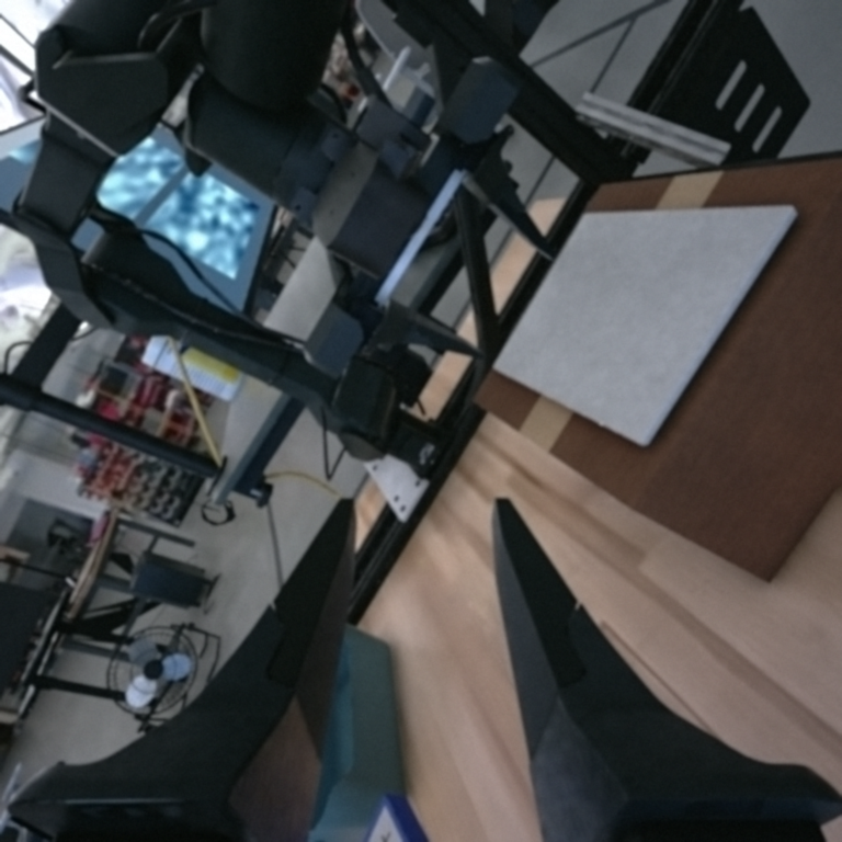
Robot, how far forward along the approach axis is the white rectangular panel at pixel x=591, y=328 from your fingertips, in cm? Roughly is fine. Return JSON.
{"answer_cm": 19}
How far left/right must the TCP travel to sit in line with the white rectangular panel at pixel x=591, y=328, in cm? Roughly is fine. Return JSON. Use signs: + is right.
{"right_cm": 10}
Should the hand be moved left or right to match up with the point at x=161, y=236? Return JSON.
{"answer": "left"}
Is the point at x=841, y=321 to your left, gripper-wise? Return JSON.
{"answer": false}
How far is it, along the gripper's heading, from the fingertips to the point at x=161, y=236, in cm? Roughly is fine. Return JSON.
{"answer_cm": 37}
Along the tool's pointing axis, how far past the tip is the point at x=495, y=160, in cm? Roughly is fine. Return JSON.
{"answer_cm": 22}
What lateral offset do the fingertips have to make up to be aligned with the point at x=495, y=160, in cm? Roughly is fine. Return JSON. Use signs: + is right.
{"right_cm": 4}
